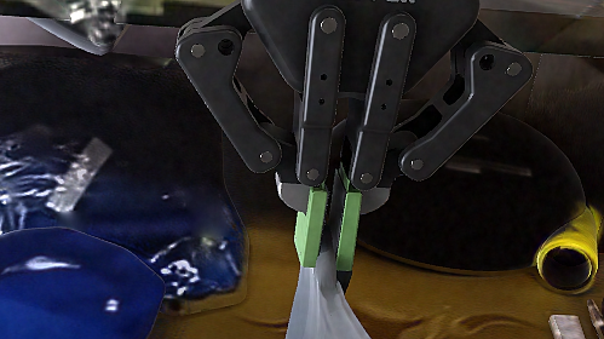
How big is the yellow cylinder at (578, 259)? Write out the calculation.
True size ≈ 5.0 cm
Edge pixels: (555, 230), (593, 277)
Size in the image = sqrt((593 - 555)^2 + (277 - 230)^2) = 60 px
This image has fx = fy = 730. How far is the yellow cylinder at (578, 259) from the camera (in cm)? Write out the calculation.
Depth = focal length * true size / size in the image = 730 * 5.0 / 60 = 60.8 cm
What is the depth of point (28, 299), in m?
0.476
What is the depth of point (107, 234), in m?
0.577
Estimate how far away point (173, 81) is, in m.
0.722
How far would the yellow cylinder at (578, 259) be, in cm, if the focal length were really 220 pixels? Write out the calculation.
Depth = focal length * true size / size in the image = 220 * 5.0 / 60 = 18.3 cm
